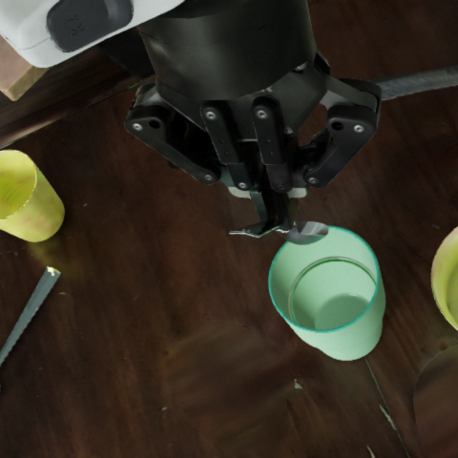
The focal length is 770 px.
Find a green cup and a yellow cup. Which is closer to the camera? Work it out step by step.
Green cup: pixel (349, 315), depth ≈ 70.3 cm
Yellow cup: pixel (19, 194), depth ≈ 81.9 cm
Comparison: 70.3 < 81.9
Answer: green cup
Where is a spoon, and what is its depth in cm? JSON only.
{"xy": [301, 234], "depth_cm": 48.6}
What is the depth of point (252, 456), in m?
0.680
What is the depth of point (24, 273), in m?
0.804
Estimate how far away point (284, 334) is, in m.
0.716
